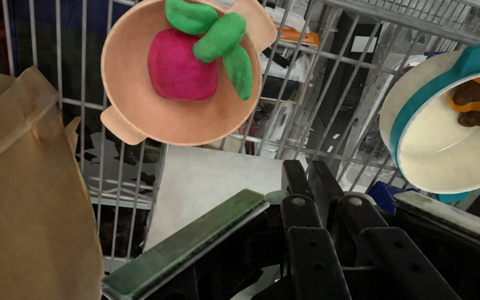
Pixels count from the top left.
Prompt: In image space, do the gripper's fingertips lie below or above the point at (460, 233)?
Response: Above

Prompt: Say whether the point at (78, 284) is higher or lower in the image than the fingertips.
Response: Lower

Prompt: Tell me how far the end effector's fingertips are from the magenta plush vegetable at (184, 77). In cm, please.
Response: Approx. 13.4 cm

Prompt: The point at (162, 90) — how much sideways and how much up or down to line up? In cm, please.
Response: Left by 9.2 cm / up by 1.6 cm

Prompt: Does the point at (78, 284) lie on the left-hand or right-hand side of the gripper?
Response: Left

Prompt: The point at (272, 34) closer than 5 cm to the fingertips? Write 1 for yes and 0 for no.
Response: 0

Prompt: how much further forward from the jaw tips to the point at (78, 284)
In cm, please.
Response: Approx. 17.1 cm

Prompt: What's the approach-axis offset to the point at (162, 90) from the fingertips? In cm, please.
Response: Approx. 12.6 cm

